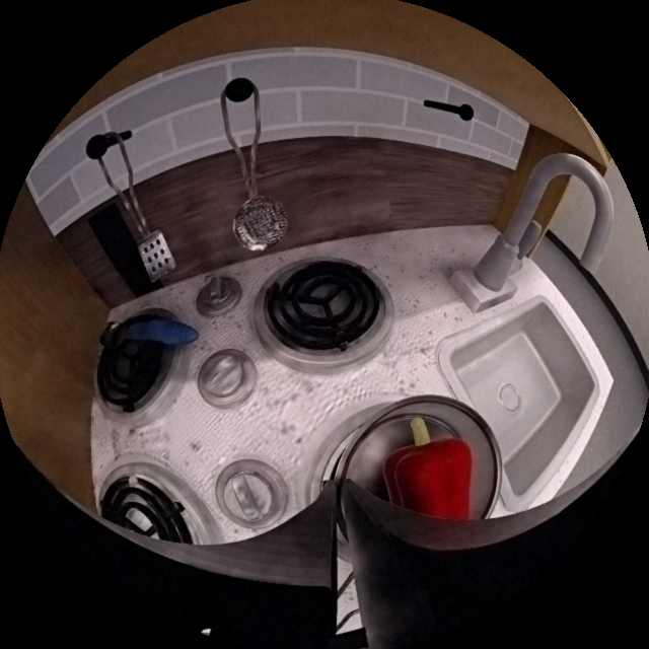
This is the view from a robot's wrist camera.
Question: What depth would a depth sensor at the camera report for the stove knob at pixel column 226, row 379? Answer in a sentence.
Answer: Measured from the camera, the stove knob at pixel column 226, row 379 is 16.3 centimetres away.

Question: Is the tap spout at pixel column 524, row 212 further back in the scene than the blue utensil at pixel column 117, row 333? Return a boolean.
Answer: false

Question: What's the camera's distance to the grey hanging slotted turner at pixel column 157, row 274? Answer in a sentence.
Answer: The grey hanging slotted turner at pixel column 157, row 274 lies at roughly 17.1 centimetres from the camera.

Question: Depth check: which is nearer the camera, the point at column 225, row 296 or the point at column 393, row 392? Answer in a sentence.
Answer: Of the point at column 225, row 296 and the point at column 393, row 392, nearest the camera position is the point at column 393, row 392.

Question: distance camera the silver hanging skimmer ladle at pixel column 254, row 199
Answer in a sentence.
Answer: Along the camera's viewing axis, the silver hanging skimmer ladle at pixel column 254, row 199 is 15.5 centimetres out.

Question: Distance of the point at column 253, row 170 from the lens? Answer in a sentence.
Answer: The point at column 253, row 170 appears at a camera distance of 13.6 centimetres.

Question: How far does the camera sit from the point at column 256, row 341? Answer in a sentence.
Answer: From the lens, the point at column 256, row 341 is about 19.6 centimetres away.

